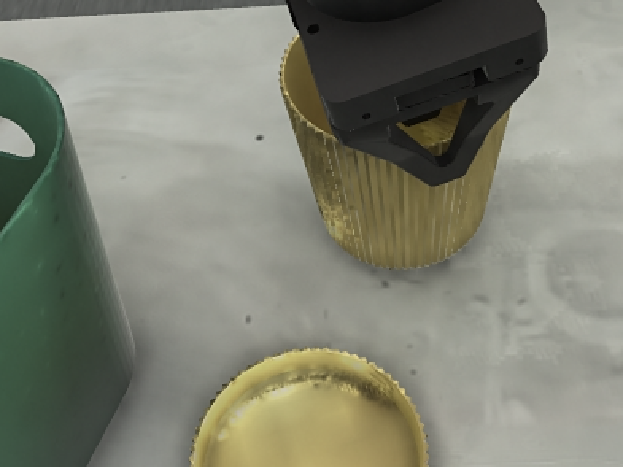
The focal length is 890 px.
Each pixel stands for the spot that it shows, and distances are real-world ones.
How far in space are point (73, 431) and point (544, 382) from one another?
0.19 metres

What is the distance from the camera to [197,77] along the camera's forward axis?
510 millimetres

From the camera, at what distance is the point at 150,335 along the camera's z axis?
0.41m

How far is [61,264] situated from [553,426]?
20.2 centimetres

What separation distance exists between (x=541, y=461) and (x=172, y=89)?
28.4 centimetres

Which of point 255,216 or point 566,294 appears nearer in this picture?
point 566,294

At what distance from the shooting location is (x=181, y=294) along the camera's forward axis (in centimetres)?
41.8

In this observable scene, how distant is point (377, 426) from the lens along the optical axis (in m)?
0.36

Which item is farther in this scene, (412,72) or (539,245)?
(539,245)

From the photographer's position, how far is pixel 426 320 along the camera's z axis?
397mm

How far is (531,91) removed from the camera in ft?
1.57

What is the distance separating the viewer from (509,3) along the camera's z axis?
0.807 feet

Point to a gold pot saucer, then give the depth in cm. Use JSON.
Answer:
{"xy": [332, 428], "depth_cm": 36.7}

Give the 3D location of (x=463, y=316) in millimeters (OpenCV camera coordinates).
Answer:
(67, 37, 396)

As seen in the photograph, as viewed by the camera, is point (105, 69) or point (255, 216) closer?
point (255, 216)

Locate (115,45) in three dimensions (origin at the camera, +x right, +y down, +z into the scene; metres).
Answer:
(-0.119, -0.114, 0.535)

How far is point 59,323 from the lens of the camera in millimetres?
307

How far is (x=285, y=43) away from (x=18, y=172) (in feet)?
0.70
